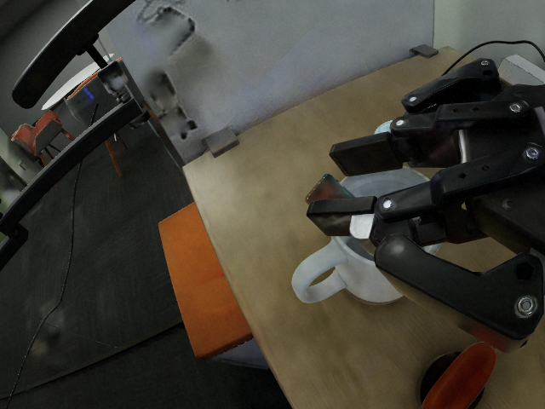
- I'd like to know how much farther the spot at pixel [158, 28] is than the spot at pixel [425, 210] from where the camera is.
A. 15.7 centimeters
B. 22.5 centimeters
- B. 22.5 centimeters
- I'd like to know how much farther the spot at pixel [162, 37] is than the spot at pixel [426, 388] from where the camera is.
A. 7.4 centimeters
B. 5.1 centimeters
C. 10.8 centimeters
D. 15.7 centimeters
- D. 15.7 centimeters
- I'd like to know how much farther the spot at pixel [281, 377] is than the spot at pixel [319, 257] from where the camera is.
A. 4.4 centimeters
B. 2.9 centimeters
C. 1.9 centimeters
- A. 4.4 centimeters
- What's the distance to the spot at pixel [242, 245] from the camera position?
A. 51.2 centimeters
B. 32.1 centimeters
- B. 32.1 centimeters
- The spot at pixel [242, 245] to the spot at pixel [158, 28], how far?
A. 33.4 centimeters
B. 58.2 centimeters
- A. 33.4 centimeters
